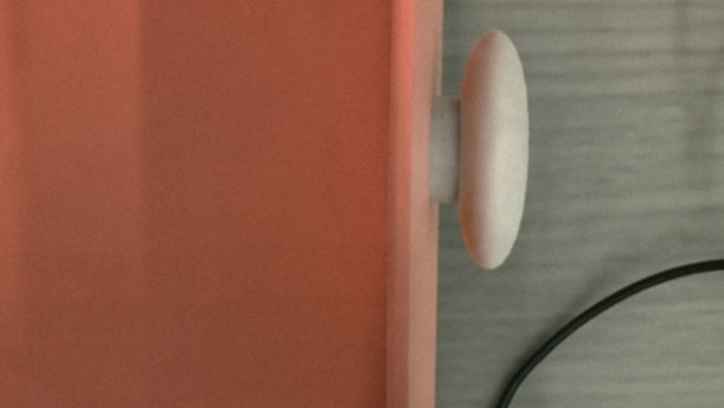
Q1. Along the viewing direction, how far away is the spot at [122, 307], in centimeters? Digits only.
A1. 14.5

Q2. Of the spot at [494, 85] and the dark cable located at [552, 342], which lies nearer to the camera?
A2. spot at [494, 85]

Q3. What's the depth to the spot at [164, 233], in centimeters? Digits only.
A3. 14.3

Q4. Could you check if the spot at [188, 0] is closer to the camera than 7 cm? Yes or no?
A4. no

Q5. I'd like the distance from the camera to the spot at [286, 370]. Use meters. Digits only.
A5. 0.144

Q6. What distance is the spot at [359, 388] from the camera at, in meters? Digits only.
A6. 0.144

